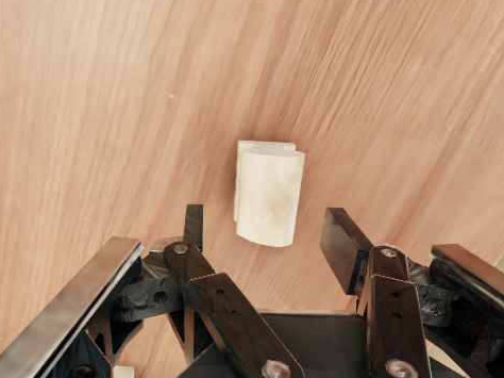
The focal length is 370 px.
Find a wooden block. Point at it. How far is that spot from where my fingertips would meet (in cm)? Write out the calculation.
Where the fingertips would meet: at (261, 221), depth ≈ 17.2 cm
Wooden block: at (270, 195), depth ≈ 18.2 cm
Ahead = object depth - fingertip depth = 18.2 - 17.2 = 1.0 cm
Right of the fingertips ≈ 0.6 cm
Down from the fingertips ≈ -1.3 cm
Distance = √(ahead² + right² + down²) = √(1.0² + 0.6² + (-1.3)²) = 1.7 cm
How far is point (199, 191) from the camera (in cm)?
21.4
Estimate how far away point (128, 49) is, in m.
0.180
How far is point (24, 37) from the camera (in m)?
0.177
